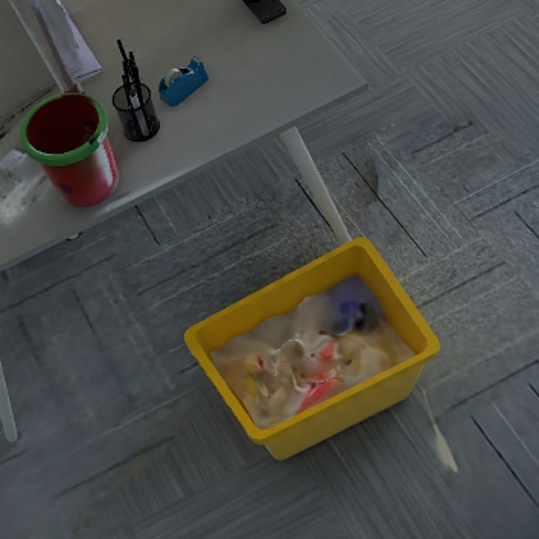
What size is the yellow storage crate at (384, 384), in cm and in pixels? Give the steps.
Physical size ≈ 54.4 cm
Opposite edges: (225, 401), (411, 301)
Size in the image = √((411 - 225)² + (401 - 301)²) = 211 px
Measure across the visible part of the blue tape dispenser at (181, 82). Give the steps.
Physical size ≈ 12.7 cm
Opposite edges: (161, 99), (203, 64)
Size in the image = √((203 - 161)² + (99 - 64)²) = 55 px
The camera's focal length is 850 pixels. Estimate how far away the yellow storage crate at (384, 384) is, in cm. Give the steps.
Depth = focal length · physical size / size in the image = 850 · 54.4 / 211 = 219.1 cm
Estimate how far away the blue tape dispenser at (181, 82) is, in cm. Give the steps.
Depth = focal length · physical size / size in the image = 850 · 12.7 / 55 = 196.3 cm
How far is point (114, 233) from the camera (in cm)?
279.3
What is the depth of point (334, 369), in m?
2.266
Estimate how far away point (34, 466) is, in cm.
243.8
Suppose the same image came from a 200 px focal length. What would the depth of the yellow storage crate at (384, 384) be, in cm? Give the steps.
Depth = focal length · physical size / size in the image = 200 · 54.4 / 211 = 51.6 cm
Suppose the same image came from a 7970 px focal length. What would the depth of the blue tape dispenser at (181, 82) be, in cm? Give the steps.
Depth = focal length · physical size / size in the image = 7970 · 12.7 / 55 = 1840.3 cm
